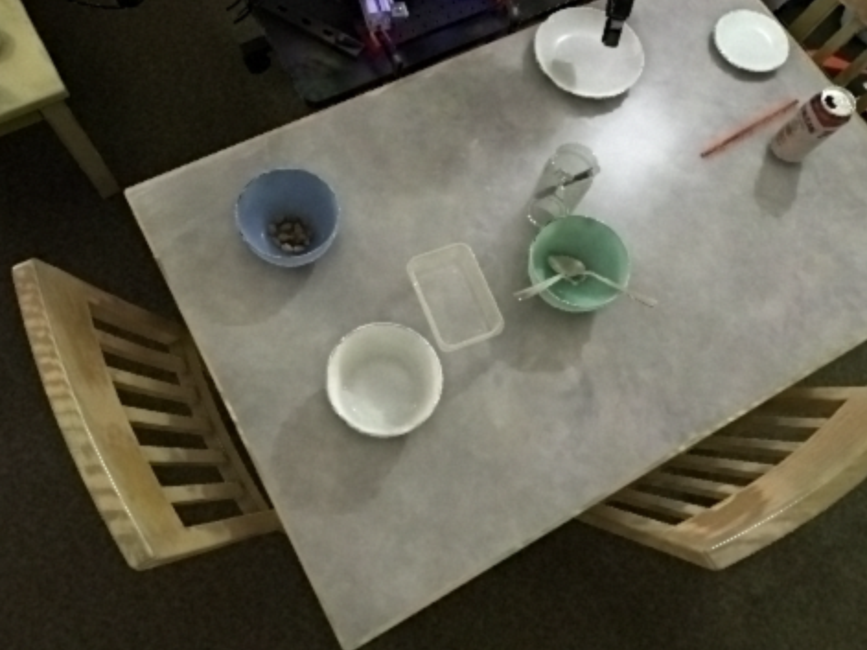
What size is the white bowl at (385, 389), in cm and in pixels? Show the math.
True span ≈ 15.8 cm
Edge pixels: (323, 379), (441, 379)
Span in pixels = 441 - 323 = 118 px
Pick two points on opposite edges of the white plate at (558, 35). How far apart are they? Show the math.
True span ≈ 19.6 cm
Edge pixels: (533, 52), (642, 52)
Span in pixels = 642 - 533 = 109 px
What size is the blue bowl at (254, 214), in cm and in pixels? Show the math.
True span ≈ 15.2 cm
Edge pixels: (241, 192), (332, 238)
Span in pixels = sqrt((332 - 241)^2 + (238 - 192)^2) = 102 px
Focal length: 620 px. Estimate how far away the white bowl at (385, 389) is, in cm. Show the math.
Distance = focal length * true span / span in pixels = 620 * 15.8 / 118 = 83.0 cm
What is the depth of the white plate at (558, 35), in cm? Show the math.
Distance = focal length * true span / span in pixels = 620 * 19.6 / 109 = 111.5 cm
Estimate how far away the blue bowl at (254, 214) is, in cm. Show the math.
Distance = focal length * true span / span in pixels = 620 * 15.2 / 102 = 92.4 cm
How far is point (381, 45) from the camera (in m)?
1.080
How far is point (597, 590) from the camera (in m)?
1.553
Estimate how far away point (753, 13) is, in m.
1.145
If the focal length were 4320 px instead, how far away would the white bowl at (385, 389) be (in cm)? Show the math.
Distance = focal length * true span / span in pixels = 4320 * 15.8 / 118 = 578.4 cm
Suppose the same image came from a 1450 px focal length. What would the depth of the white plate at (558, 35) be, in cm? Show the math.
Distance = focal length * true span / span in pixels = 1450 * 19.6 / 109 = 260.7 cm
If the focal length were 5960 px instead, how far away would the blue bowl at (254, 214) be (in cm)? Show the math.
Distance = focal length * true span / span in pixels = 5960 * 15.2 / 102 = 888.2 cm
